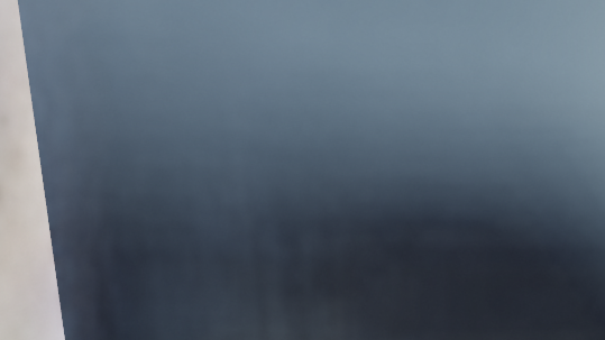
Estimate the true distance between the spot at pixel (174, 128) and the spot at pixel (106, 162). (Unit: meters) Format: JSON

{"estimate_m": 0.007}

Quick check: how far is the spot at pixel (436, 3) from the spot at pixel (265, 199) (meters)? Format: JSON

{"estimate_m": 0.022}

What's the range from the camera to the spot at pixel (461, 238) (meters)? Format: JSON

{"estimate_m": 0.090}

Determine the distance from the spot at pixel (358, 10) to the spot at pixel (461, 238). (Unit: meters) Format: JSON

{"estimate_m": 0.022}

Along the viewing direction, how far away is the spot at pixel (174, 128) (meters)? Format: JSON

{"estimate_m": 0.089}

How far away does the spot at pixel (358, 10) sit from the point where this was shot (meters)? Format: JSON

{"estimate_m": 0.084}

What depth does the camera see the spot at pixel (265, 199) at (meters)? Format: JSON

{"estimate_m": 0.091}

